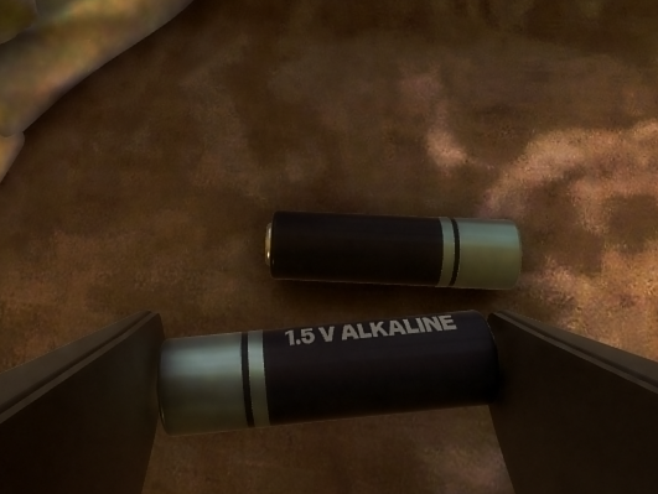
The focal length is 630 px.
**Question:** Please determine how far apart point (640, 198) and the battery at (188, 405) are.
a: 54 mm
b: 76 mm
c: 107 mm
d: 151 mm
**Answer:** c: 107 mm

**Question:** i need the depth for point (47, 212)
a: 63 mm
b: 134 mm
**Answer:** b: 134 mm

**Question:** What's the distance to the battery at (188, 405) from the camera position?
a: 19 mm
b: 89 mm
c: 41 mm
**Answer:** b: 89 mm

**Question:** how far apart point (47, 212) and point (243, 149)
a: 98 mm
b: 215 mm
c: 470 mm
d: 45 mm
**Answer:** d: 45 mm

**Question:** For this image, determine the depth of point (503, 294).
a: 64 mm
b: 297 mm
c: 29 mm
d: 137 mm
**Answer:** d: 137 mm

